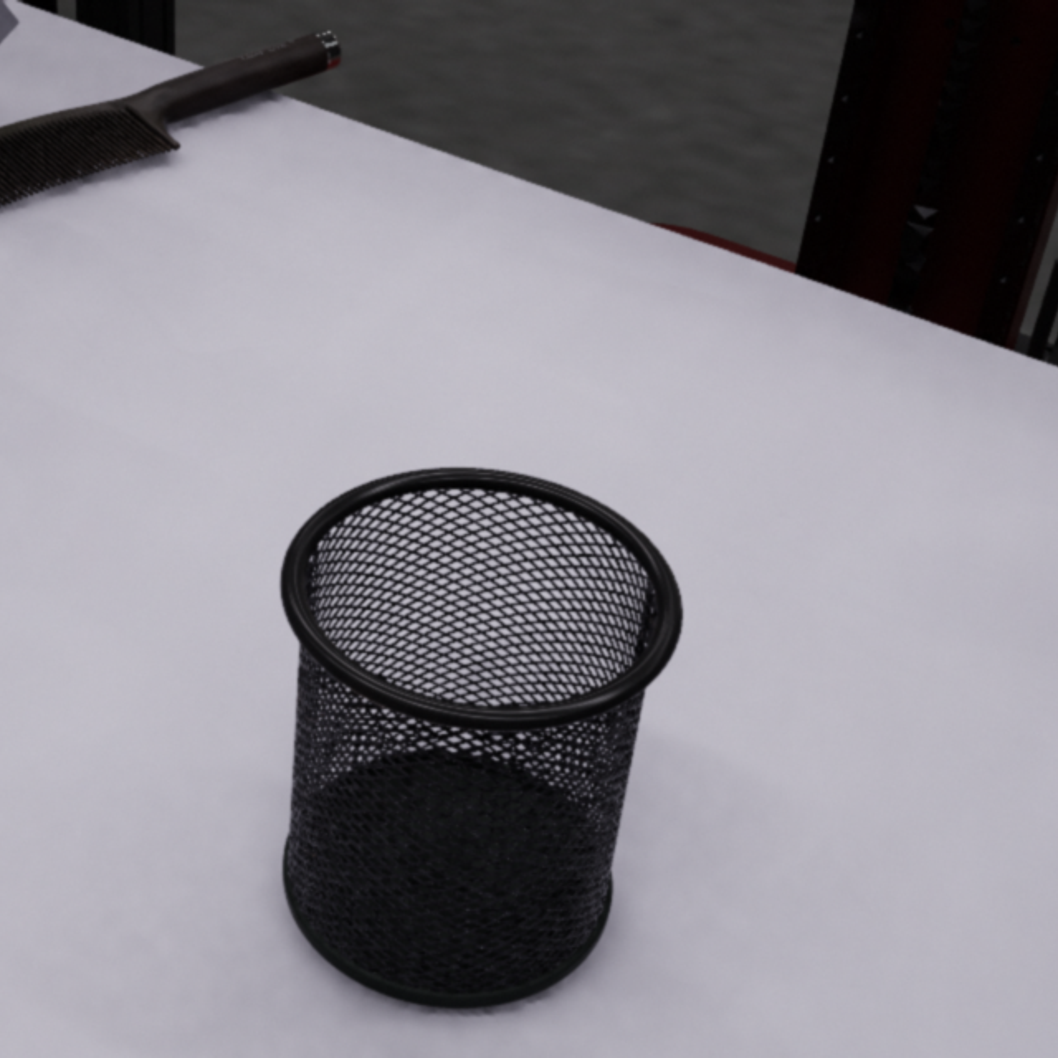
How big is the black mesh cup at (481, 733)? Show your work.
Physical size ≈ 12.9 cm
Edge pixels: (481, 468), (481, 1007)
Size in the image = 1007 - 468 = 539 px
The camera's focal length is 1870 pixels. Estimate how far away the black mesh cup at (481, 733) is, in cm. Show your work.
Depth = focal length · physical size / size in the image = 1870 · 12.9 / 539 = 44.8 cm
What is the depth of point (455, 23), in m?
2.601
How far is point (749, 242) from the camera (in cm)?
213.5
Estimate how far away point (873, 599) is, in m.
0.588
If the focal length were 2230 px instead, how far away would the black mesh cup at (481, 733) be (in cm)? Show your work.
Depth = focal length · physical size / size in the image = 2230 · 12.9 / 539 = 53.4 cm
